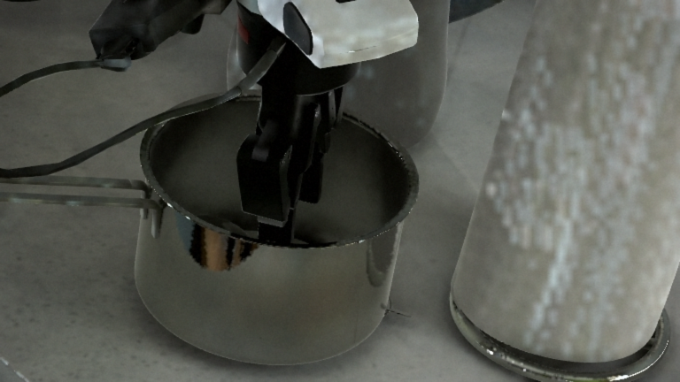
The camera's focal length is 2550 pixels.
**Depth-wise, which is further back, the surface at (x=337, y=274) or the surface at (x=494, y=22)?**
The surface at (x=494, y=22)

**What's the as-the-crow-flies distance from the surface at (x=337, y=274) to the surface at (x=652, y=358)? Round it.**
0.2 metres

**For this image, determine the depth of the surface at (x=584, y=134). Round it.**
1.5 metres

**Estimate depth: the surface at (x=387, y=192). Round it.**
1.6 metres

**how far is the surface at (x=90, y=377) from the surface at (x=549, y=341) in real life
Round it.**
0.3 metres

